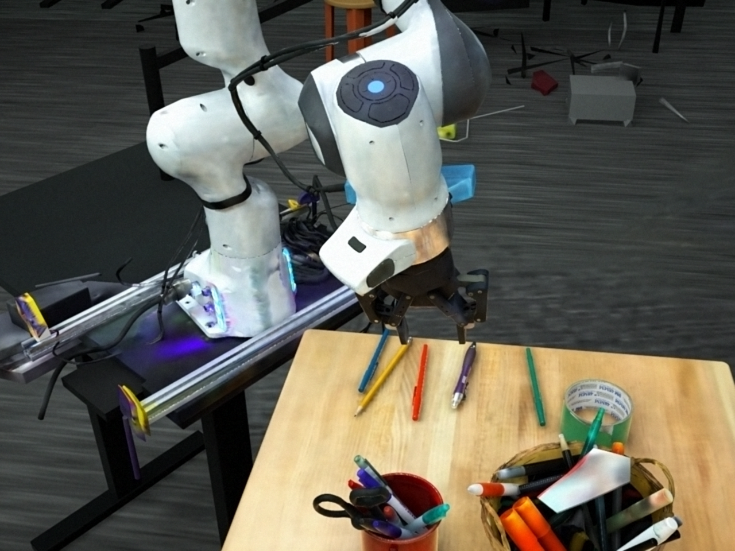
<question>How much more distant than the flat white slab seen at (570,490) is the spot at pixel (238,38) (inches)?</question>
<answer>About 12.1 inches.</answer>
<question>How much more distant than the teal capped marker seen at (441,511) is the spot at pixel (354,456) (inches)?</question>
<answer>About 8.8 inches.</answer>
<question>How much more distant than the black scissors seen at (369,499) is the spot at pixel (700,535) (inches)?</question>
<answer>About 4.6 inches.</answer>
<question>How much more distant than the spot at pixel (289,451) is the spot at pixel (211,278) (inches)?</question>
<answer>About 11.4 inches.</answer>
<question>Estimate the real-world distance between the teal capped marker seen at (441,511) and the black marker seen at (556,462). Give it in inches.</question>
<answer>About 5.3 inches.</answer>
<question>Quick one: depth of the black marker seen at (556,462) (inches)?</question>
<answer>About 32.8 inches.</answer>
